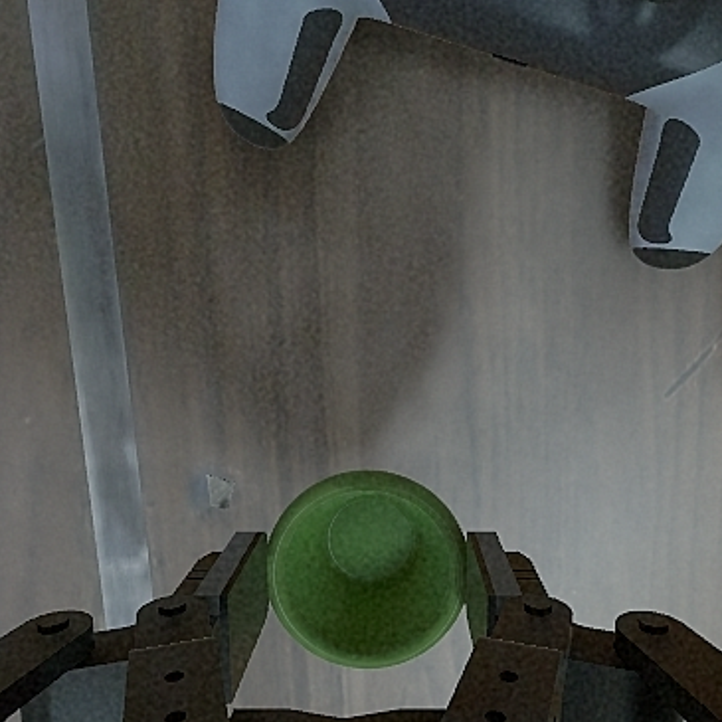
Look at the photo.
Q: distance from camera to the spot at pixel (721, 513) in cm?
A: approximately 22.3 centimeters
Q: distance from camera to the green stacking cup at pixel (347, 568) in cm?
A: approximately 18.5 centimeters
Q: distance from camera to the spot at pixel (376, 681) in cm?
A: approximately 23.7 centimeters
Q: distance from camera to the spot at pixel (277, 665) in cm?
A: approximately 23.8 centimeters
